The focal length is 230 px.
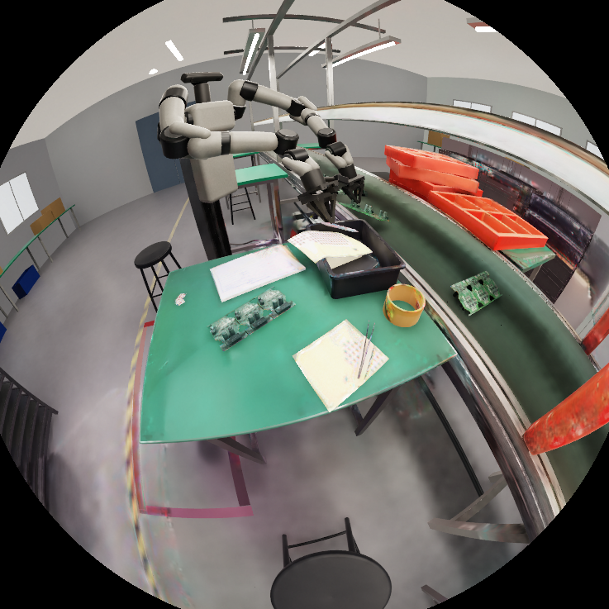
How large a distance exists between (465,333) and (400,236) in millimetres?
390

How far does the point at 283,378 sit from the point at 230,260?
398 mm

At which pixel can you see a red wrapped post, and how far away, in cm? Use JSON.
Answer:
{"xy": [527, 431], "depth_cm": 20.9}

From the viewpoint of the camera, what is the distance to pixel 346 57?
3.386 ft

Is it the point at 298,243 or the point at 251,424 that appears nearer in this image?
the point at 251,424

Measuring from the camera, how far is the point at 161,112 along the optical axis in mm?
377

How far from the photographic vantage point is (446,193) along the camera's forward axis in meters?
0.88

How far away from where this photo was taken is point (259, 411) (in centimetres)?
33.0

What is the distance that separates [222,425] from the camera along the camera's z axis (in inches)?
12.26

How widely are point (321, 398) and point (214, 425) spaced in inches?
7.05

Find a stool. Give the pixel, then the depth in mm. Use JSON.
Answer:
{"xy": [311, 559], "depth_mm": 299}

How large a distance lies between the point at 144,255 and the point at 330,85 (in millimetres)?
1918

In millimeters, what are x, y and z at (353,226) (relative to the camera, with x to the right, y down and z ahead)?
(143, -227, 633)

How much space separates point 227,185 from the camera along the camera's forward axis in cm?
82.2

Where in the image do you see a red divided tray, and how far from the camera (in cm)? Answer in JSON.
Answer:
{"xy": [466, 211], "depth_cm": 71.8}

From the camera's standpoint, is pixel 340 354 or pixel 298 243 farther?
pixel 298 243

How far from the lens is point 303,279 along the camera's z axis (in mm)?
549

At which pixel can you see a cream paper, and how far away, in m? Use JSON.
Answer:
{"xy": [331, 365], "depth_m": 0.383}

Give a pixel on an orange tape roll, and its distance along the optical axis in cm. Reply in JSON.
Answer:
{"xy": [402, 291], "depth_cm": 46.5}

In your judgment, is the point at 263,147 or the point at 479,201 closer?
the point at 263,147

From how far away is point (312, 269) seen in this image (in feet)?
1.89

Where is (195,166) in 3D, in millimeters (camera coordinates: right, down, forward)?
(-419, -528, 696)
